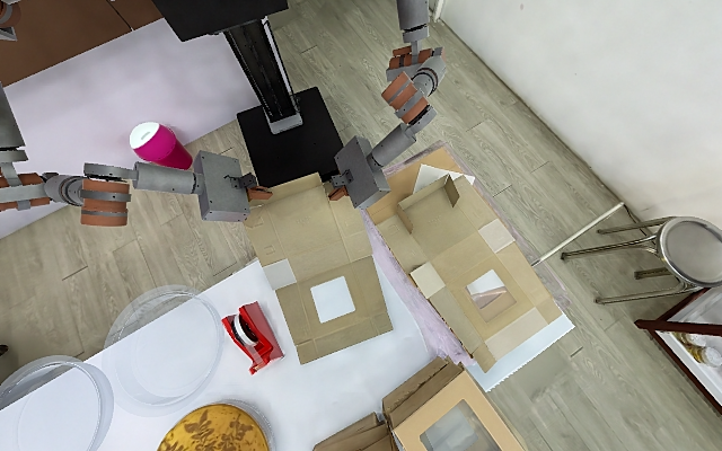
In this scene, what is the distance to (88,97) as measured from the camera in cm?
132.3

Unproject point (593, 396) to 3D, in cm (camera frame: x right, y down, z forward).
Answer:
(119.7, 87.8, 137.4)

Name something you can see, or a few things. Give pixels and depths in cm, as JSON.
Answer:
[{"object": "tape roll", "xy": [239, 328], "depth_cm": 62.8}, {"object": "metal stool", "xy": [684, 253], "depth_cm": 109.6}, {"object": "clear plastic cake lid", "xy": [139, 362], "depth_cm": 71.1}, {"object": "red tape dispenser", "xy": [269, 352], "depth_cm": 66.8}, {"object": "unfolded brown box", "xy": [449, 227], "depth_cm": 74.5}]

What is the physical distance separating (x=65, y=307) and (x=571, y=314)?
2894 millimetres

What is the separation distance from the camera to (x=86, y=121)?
1.40m

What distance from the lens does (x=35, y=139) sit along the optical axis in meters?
1.35

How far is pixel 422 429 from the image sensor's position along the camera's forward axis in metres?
0.46

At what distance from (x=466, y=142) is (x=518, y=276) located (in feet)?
4.38

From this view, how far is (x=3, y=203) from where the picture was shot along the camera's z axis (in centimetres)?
52.3

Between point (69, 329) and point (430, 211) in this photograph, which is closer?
point (430, 211)

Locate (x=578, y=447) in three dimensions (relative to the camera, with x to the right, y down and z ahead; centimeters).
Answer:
(106.9, 109.1, 131.6)

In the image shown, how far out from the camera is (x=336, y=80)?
1972 mm

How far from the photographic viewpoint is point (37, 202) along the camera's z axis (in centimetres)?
56.1

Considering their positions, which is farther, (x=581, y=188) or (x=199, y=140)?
(x=199, y=140)

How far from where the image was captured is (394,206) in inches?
30.31

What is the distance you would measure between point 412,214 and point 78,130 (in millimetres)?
1835

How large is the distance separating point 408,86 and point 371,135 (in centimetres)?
141.7

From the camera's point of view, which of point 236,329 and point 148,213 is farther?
point 148,213
